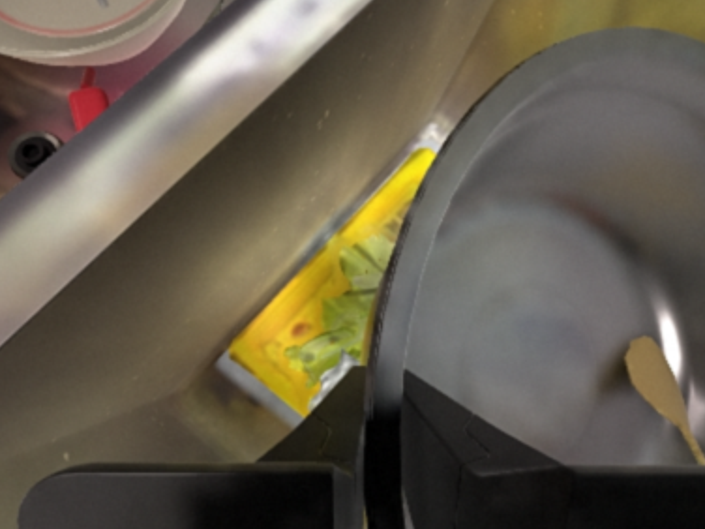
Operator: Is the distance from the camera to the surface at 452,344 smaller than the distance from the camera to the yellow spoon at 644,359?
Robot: Yep.
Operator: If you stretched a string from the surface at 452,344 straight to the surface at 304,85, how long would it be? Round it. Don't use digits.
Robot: Five inches.
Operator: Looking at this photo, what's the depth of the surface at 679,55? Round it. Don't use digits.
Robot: Five inches.
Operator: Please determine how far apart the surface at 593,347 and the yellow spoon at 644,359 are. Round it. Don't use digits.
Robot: One inch.
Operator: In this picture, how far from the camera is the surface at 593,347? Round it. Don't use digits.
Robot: Eight inches.
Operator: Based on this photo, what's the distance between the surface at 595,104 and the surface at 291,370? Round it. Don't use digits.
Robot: Nine inches.
